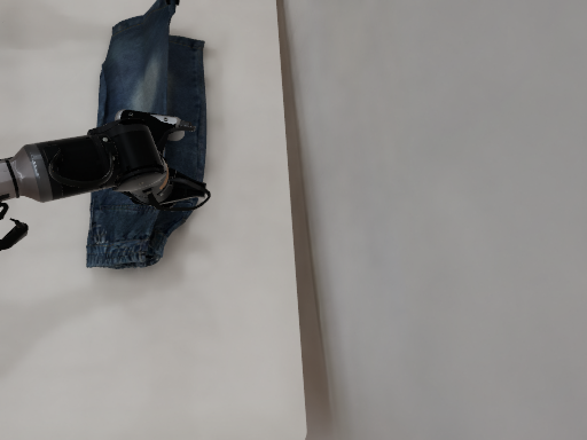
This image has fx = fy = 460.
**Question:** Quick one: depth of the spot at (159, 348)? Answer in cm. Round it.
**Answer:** 75 cm

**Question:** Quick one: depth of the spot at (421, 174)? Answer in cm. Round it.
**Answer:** 55 cm

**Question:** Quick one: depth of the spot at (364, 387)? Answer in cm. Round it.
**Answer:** 73 cm

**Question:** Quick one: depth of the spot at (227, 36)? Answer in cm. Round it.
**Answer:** 102 cm

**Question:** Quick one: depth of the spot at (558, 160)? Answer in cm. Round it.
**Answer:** 36 cm

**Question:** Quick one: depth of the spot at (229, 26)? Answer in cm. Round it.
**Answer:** 103 cm

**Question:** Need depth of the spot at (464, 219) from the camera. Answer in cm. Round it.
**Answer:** 48 cm

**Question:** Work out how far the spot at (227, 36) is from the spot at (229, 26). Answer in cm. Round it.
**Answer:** 3 cm

